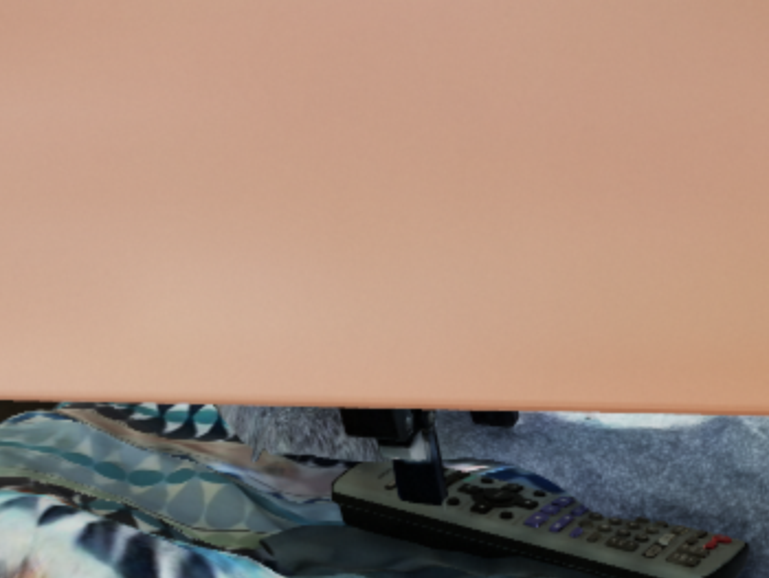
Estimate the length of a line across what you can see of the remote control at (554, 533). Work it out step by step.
Actual span: about 19.4 cm
Edges: (331, 484), (737, 574)
Span in pixels = sqrt((737 - 331)^2 + (574 - 484)^2) = 416 px
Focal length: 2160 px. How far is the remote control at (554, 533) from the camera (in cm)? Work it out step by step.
Distance = focal length * actual span / span in pixels = 2160 * 19.4 / 416 = 100.7 cm
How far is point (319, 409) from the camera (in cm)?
104.8
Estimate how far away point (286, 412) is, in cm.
105.9
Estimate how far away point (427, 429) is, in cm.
90.6
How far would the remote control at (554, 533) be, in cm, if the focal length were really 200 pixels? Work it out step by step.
Distance = focal length * actual span / span in pixels = 200 * 19.4 / 416 = 9.3 cm
